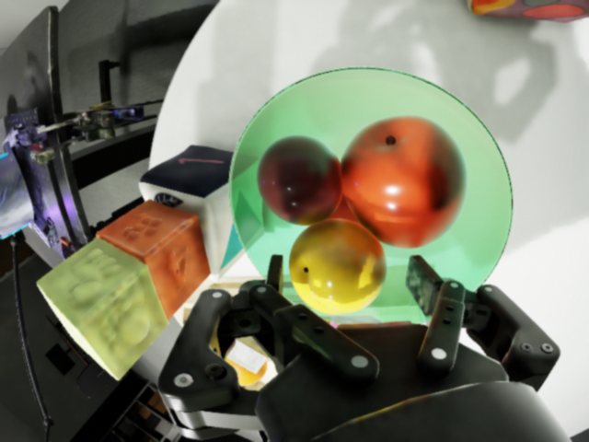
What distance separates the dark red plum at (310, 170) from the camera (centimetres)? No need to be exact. ~14 cm.
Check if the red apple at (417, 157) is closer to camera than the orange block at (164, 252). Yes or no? Yes.
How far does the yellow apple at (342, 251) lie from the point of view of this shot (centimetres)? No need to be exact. ~14 cm.
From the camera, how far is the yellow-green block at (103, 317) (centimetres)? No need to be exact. ~11 cm.
